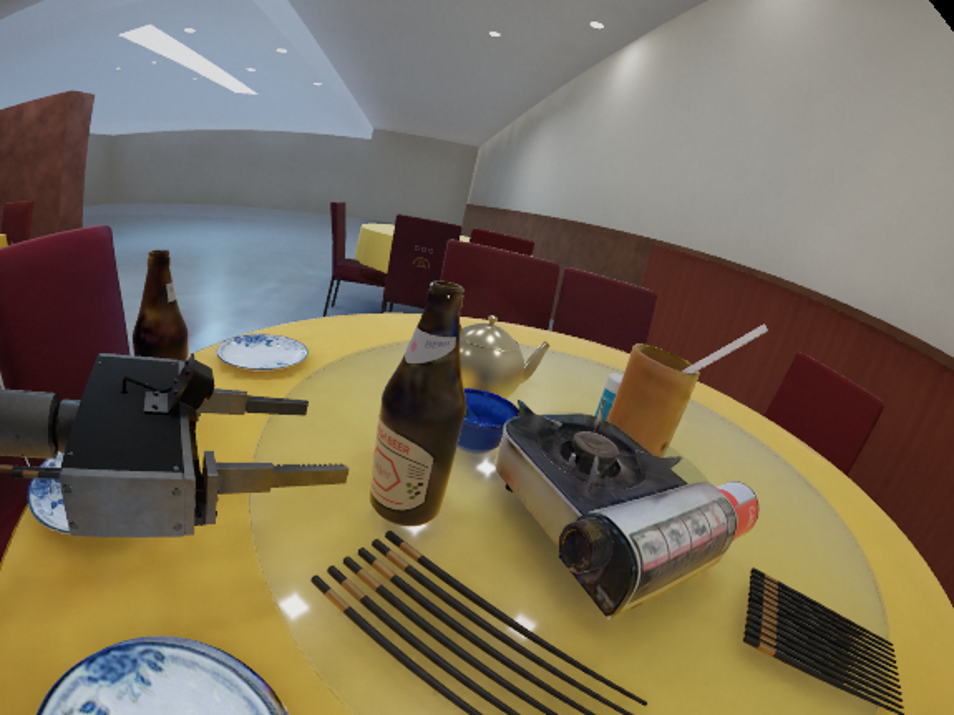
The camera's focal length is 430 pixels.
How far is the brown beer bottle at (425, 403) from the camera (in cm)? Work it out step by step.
Real size ≈ 7.0 cm
Edge pixels: (381, 397), (465, 410)
Apparent size = √((465 - 381)² + (410 - 397)²) = 85 px
Distance = focal length × real size / apparent size = 430 × 7.0 / 85 = 35.4 cm
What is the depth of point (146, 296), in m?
0.401
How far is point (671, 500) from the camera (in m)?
0.345
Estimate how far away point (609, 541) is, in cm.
29.6
